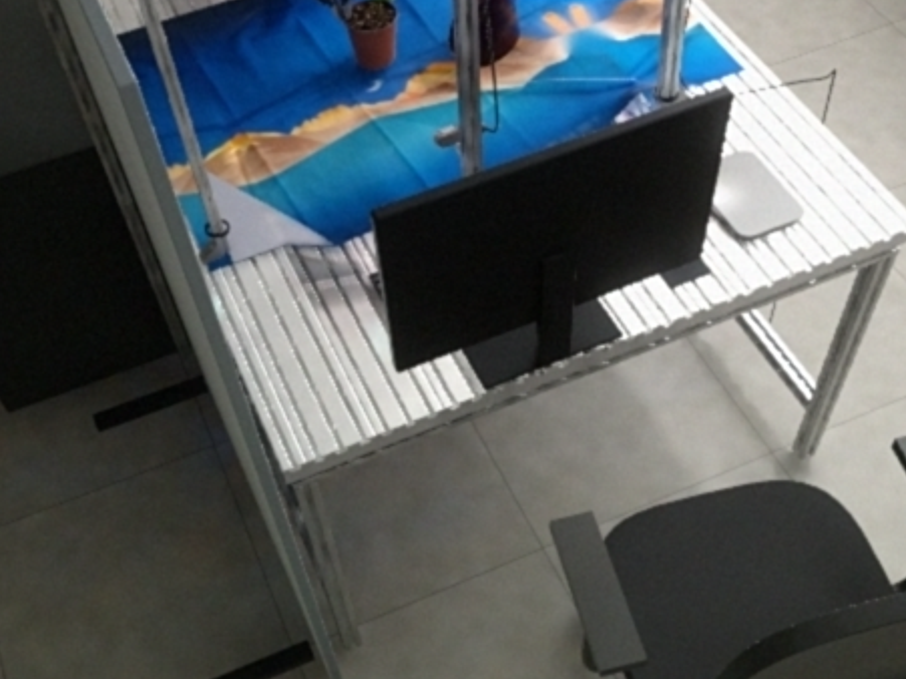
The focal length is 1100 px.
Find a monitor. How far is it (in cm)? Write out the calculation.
Position in the image: (507, 268)
Opposite edges: (385, 314), (712, 199)
Apparent size = sqrt((712 - 385)**2 + (314 - 199)**2) = 347 px
True size ~ 53.9 cm
Distance from the camera = focal length * true size / apparent size = 1100 * 53.9 / 347 = 170.9 cm
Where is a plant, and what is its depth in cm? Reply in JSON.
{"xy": [372, 35], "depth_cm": 217.7}
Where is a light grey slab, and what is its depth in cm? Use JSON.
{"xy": [748, 183], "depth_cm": 201.1}
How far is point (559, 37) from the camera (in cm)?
230.8
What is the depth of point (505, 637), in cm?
238.3
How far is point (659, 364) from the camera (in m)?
2.762
